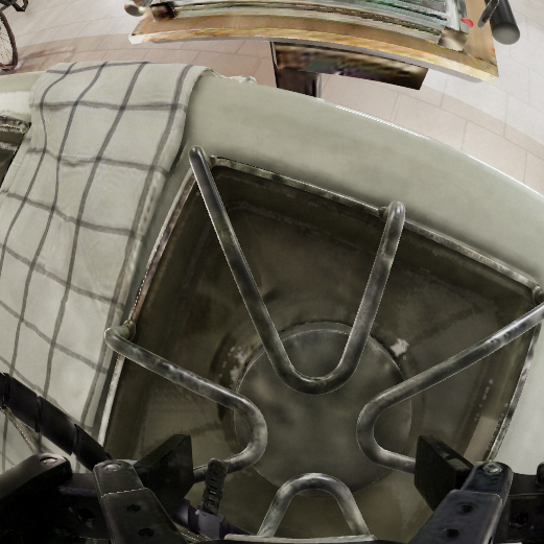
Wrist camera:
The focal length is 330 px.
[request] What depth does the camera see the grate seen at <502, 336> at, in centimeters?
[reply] 11.5 cm
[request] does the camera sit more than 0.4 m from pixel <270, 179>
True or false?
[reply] False
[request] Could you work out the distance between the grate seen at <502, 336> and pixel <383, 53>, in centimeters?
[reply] 49.9 cm
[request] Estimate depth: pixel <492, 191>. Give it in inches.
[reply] 5.8 in
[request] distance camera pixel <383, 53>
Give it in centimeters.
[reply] 42.9 cm
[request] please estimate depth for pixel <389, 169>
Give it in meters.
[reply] 0.158 m
